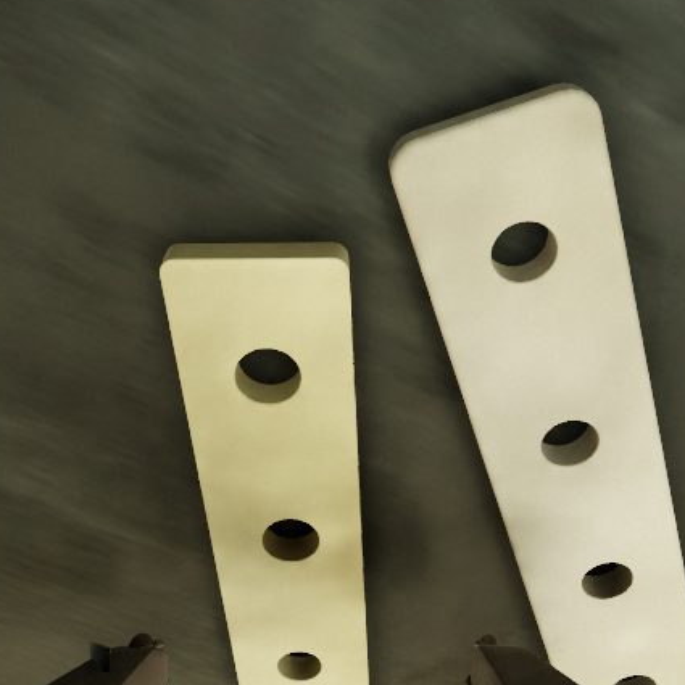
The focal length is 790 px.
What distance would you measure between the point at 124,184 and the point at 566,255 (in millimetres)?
67

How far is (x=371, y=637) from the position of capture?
6.73 inches

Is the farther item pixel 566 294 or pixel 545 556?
pixel 545 556

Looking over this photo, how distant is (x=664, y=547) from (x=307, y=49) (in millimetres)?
110

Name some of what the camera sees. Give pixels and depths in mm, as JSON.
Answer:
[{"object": "whitish strip", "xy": [461, 168], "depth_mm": 111}, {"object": "pale yellow strip", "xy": [240, 426], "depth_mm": 133}]

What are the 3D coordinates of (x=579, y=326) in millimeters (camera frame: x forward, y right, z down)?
(124, 37, -3)

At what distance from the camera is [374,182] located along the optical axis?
120 mm

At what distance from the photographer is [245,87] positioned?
11.3 centimetres

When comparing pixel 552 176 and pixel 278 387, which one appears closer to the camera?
pixel 552 176

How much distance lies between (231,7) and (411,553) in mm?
105

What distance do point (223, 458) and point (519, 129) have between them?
2.83 inches

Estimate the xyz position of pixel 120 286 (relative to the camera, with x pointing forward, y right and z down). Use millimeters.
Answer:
(128, -36, -9)

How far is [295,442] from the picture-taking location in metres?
0.14

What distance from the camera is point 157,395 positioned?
13.8cm

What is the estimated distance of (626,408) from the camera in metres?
0.13

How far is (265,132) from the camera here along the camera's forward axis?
0.12 meters

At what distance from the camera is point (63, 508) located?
151 millimetres

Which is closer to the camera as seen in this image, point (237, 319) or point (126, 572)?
point (237, 319)
